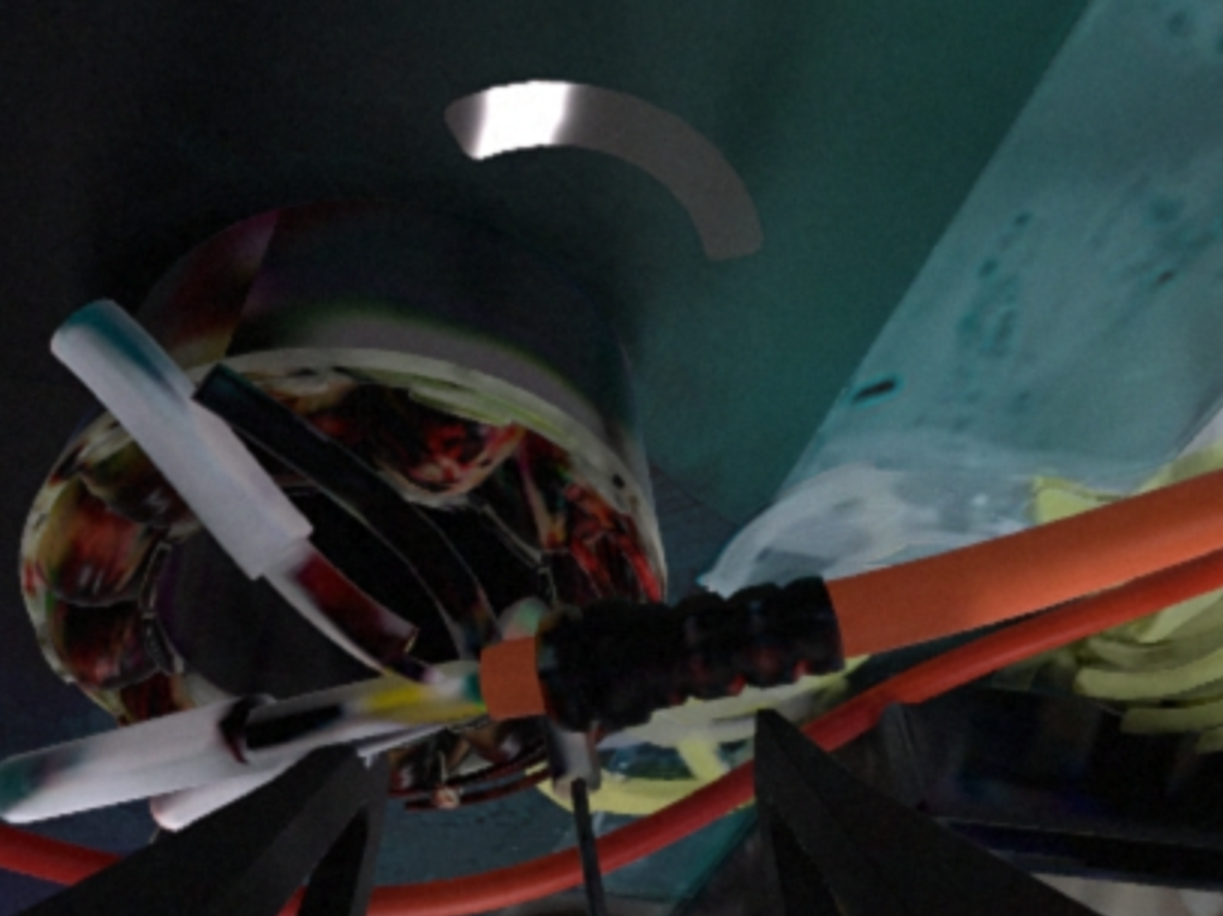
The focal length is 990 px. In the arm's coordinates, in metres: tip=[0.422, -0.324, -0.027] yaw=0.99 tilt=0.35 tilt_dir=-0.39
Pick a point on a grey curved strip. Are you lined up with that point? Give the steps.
Grey curved strip: at (725, 214)
Spot straight below the gripper: (563, 606)
Gap right in the image ~ 0.039 m
Gap up in the image ~ 0.044 m
Image right, in the arm's axes = (cos(yaw), sin(yaw)) = (cos(0.99), sin(0.99)) = (0.549, 0.836)
Image up, in the arm's axes = (-sin(yaw), cos(yaw)) = (-0.836, 0.549)
Move = gap right * image right + gap up * image up = 0.039 * (0.549, 0.836) + 0.044 * (-0.836, 0.549) = (-0.015, 0.057) m
Goal = tip + move = (0.422, -0.324) + (-0.015, 0.057) = (0.407, -0.267) m
Length of the move = sqrt((-0.015)**2 + 0.057**2) = 0.059 m
Lined up (within 0.02 m)? 0.059 >= 0.02, so no
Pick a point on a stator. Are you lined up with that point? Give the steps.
Stator: at (223, 647)
Spot straight below the gripper: (563, 606)
Gap right in the image ~ -0.069 m
Gap up in the image ~ -0.024 m
Image right, in the arm's axes = (cos(yaw), sin(yaw)) = (cos(0.99), sin(0.99)) = (0.549, 0.836)
Image up, in the arm's axes = (-sin(yaw), cos(yaw)) = (-0.836, 0.549)
Move = gap right * image right + gap up * image up = -0.069 * (0.549, 0.836) + (-0.024) * (-0.836, 0.549) = (-0.018, -0.071) m
Goal = tip + move = (0.422, -0.324) + (-0.018, -0.071) = (0.404, -0.395) m
Length of the move = sqrt((-0.018)**2 + (-0.071)**2) = 0.073 m
Lined up (within 0.02 m)? 0.073 >= 0.02, so no
